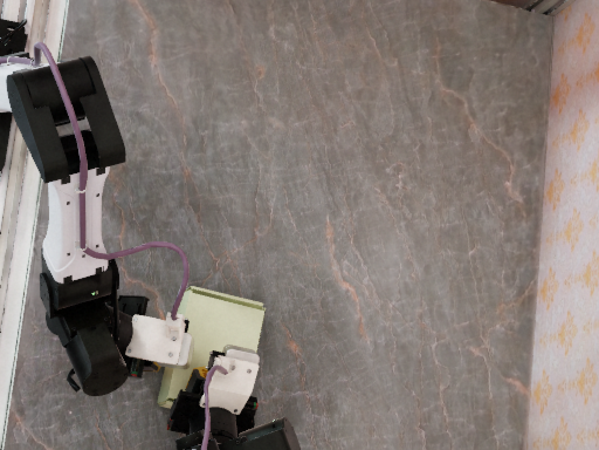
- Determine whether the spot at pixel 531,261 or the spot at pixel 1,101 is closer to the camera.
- The spot at pixel 1,101.
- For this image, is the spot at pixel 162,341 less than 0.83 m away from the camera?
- No.
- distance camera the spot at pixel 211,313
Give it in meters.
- Approx. 2.06 m.
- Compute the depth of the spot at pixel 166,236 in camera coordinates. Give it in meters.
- Approx. 2.10 m.
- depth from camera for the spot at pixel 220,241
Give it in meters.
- Approx. 2.13 m.
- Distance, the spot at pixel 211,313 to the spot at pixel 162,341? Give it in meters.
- Approx. 0.13 m.
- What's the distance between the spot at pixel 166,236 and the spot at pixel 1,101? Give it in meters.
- Approx. 0.34 m.
